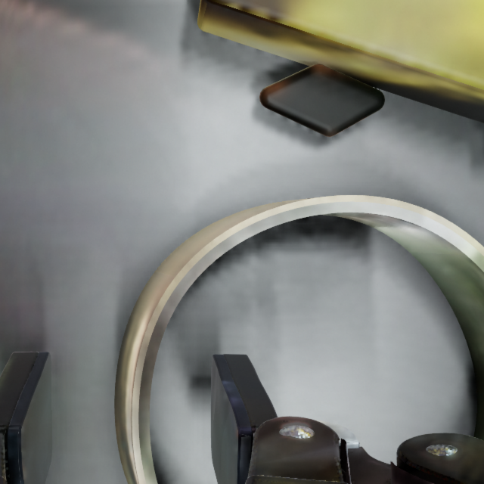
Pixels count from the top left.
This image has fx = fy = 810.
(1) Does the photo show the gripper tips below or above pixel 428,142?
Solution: below
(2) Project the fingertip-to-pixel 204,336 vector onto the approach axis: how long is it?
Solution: 1.9 centimeters
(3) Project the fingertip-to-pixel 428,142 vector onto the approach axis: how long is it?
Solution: 2.6 centimeters
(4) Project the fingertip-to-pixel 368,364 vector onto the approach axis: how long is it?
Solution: 1.7 centimeters
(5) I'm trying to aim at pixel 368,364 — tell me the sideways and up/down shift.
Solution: right 5.2 centimeters and up 0.2 centimeters
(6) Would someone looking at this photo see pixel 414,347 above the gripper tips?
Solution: yes
